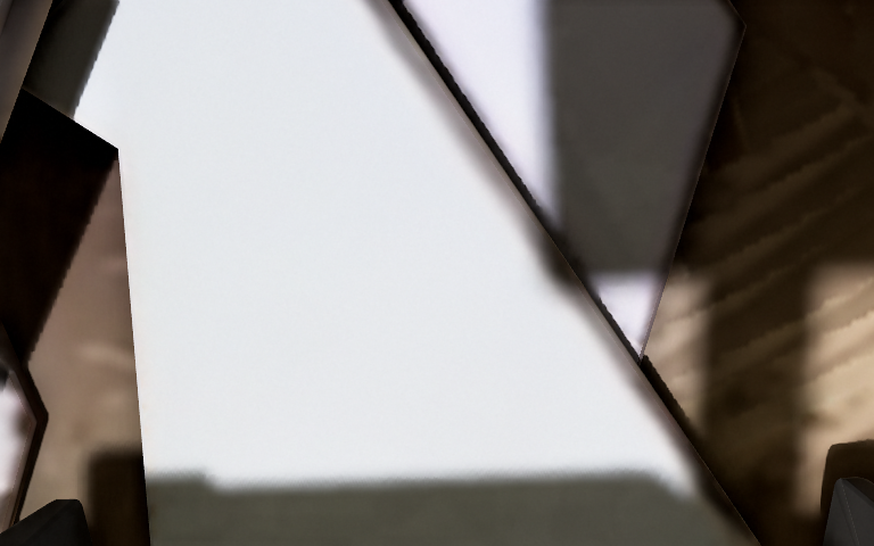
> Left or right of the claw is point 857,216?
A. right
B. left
A.
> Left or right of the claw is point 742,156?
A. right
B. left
A.
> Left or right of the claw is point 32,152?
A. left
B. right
A.
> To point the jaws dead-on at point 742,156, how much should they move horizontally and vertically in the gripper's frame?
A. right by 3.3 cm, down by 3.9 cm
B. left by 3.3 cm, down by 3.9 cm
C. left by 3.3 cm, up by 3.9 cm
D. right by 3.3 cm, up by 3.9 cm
D.
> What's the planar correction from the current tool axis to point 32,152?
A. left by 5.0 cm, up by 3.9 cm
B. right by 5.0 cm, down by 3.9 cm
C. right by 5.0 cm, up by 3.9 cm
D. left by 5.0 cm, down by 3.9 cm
A.
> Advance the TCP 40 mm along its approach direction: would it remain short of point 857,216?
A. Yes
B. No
B.
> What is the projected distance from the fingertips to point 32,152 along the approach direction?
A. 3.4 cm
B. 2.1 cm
B.
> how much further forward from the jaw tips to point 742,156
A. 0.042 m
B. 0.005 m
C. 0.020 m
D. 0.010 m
C.
